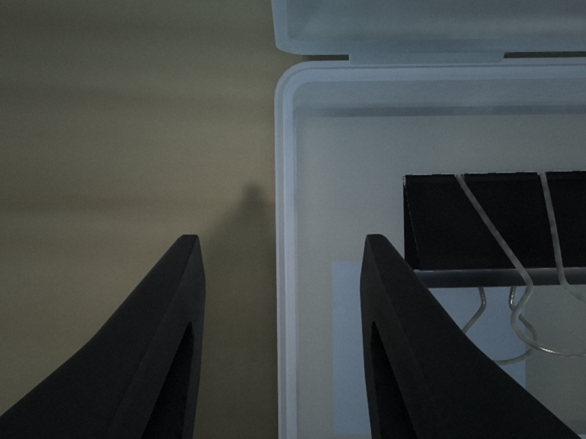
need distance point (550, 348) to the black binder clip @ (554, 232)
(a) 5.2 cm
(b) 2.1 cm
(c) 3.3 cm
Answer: c
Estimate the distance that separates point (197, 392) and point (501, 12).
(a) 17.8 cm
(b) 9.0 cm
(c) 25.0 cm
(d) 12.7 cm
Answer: b
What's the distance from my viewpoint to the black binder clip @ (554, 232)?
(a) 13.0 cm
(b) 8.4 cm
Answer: a
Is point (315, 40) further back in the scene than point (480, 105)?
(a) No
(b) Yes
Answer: a
